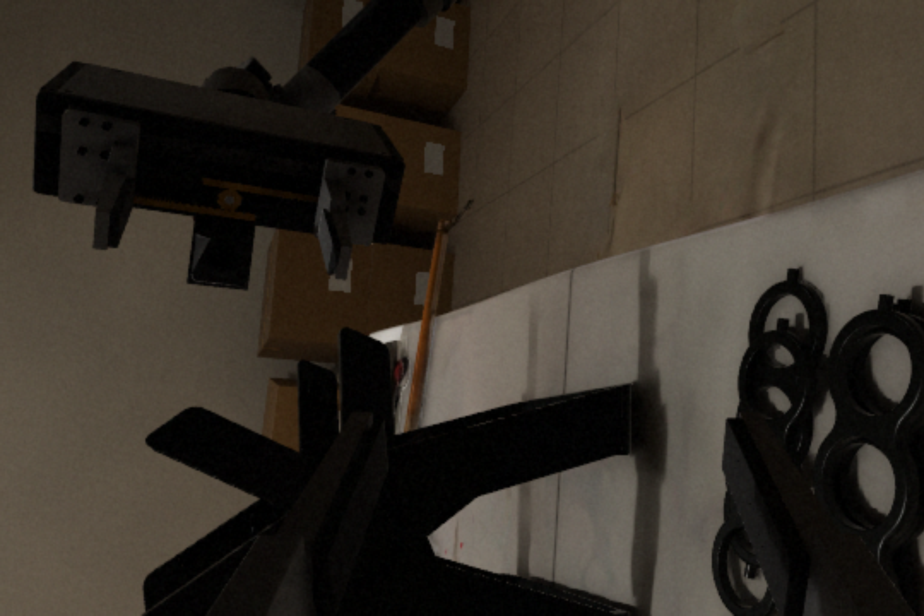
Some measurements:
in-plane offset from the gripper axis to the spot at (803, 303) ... 14.5 centimeters to the right, then 6.8 centimeters down
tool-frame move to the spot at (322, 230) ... 9.4 centimeters to the left, then 0.2 centimeters up, then 16.8 centimeters forward
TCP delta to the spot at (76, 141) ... 19.2 centimeters to the left, then 3.7 centimeters up, then 17.5 centimeters forward
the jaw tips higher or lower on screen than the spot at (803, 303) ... lower
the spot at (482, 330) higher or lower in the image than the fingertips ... higher
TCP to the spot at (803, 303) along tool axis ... 27.4 centimeters
